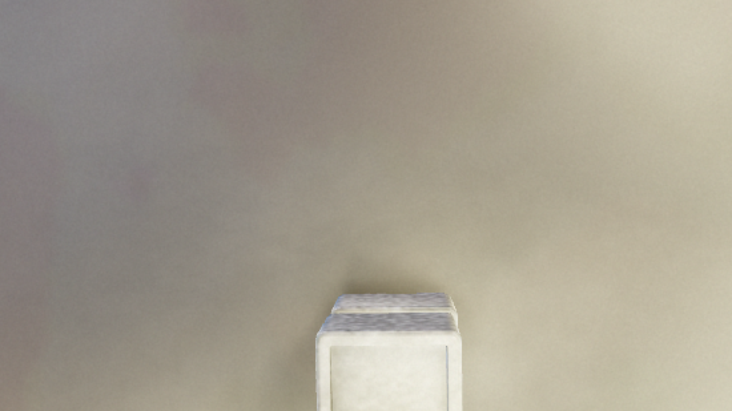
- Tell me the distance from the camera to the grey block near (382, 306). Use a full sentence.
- The distance from the camera to the grey block near (382, 306) is 21.5 cm.
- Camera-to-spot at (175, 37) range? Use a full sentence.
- The camera is separated from the spot at (175, 37) by 24.2 cm.
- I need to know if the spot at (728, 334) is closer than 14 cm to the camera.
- No.
